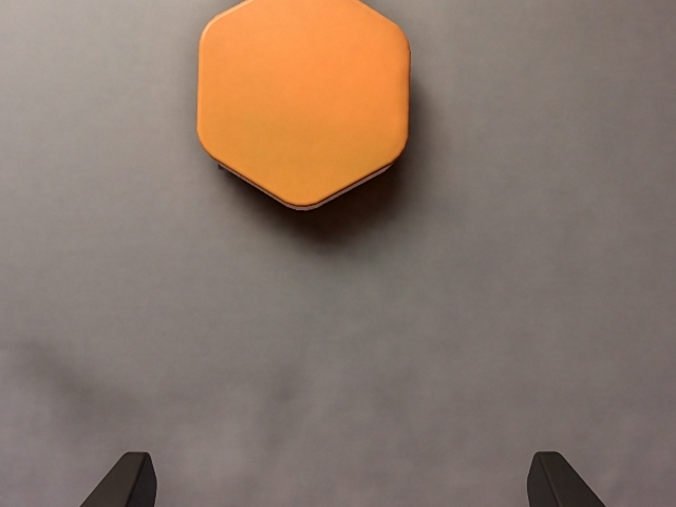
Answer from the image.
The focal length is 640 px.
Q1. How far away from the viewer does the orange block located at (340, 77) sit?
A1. Roughly 5.6 inches

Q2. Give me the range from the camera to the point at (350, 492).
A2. Roughly 6.3 inches

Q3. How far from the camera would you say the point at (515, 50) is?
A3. Roughly 6.3 inches

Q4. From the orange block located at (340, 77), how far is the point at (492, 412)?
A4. Roughly 3.5 inches

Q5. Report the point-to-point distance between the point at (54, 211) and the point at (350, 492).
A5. Roughly 3.9 inches

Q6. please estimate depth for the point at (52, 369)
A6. Roughly 6.2 inches

